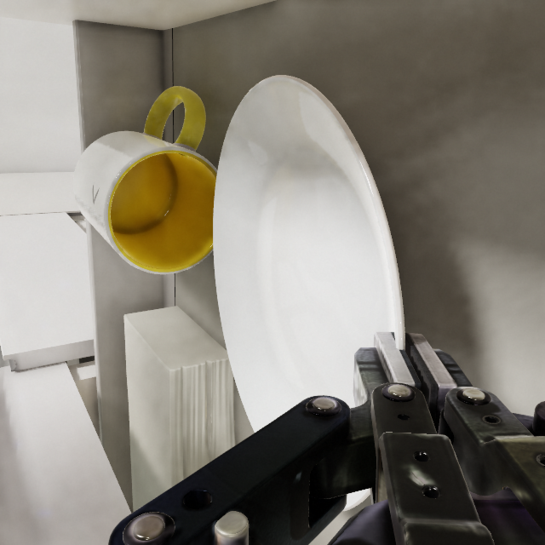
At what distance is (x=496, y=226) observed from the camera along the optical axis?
16.9 centimetres

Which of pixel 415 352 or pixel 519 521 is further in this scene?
pixel 415 352

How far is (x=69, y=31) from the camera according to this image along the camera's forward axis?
1.466 meters

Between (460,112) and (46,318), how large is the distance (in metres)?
0.474

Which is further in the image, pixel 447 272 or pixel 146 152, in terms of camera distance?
pixel 146 152

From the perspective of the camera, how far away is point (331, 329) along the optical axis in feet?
0.701

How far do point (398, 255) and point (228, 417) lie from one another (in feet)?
0.701

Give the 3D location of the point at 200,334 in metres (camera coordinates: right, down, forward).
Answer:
(-0.056, 0.048, 0.391)

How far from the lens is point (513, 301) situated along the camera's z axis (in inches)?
6.56

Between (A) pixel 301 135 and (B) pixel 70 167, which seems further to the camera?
(B) pixel 70 167

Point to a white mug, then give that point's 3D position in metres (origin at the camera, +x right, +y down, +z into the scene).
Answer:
(171, 185), at (-0.081, -0.070, 0.402)

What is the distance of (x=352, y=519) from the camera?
0.083 meters

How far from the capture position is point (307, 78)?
247mm

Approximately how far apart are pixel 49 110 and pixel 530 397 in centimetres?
162.1

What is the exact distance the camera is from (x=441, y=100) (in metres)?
0.181

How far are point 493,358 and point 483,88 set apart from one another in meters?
0.092

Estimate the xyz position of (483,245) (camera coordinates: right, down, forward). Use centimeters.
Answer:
(7.3, -0.9, 17.4)

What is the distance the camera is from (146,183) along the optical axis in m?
0.391
